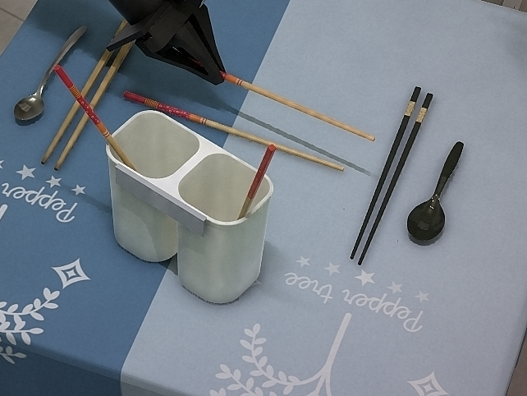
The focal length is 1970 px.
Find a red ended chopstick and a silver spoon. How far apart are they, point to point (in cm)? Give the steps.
Red ended chopstick: pixel (299, 108), depth ≈ 186.9 cm
Silver spoon: pixel (34, 109), depth ≈ 194.1 cm
Difference across the image ≈ 25.8 cm
Depth difference = 194.1 - 186.9 = 7.2 cm
Straight-line distance = √(difference across the image² + depth difference²) = √(25.8² + 7.2²) = 26.8 cm
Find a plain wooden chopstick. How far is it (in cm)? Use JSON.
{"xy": [105, 58], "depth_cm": 198.6}
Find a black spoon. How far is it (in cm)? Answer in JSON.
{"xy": [419, 227], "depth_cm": 185.6}
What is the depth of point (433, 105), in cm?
196.9
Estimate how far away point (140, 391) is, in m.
1.75
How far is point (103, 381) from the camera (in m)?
1.76
